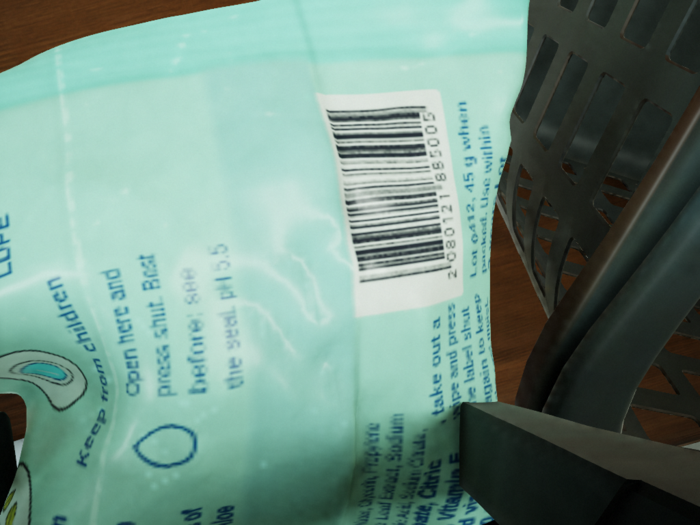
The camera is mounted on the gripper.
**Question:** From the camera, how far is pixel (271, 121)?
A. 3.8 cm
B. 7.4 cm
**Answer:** B

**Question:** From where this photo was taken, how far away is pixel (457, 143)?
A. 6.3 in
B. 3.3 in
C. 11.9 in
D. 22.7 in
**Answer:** B

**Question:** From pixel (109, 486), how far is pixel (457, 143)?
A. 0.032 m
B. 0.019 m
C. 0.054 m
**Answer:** C

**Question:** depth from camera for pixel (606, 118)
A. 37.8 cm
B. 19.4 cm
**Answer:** A

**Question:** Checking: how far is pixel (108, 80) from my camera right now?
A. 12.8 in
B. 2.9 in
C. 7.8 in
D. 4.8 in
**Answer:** B

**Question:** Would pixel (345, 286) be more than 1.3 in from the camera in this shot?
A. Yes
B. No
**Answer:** A

